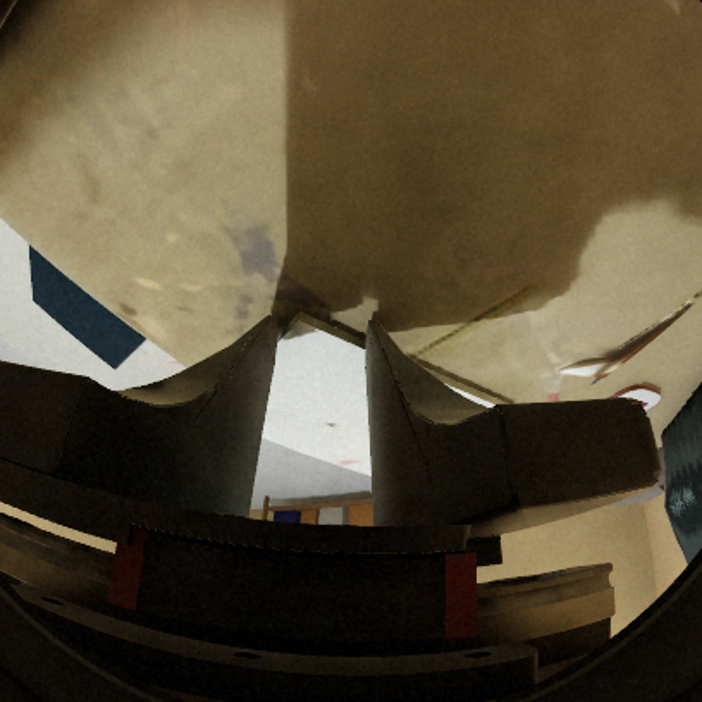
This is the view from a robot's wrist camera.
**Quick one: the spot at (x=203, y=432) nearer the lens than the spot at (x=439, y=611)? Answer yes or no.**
no

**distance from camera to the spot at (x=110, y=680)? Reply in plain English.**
About 1.0 centimetres from the camera.

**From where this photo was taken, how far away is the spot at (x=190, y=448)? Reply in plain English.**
About 7.0 centimetres.

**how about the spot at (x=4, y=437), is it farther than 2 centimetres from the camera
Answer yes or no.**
yes

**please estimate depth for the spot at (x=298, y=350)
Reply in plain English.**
It's roughly 15.8 centimetres from the lens.

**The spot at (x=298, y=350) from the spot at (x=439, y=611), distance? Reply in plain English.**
I get 13.4 centimetres.

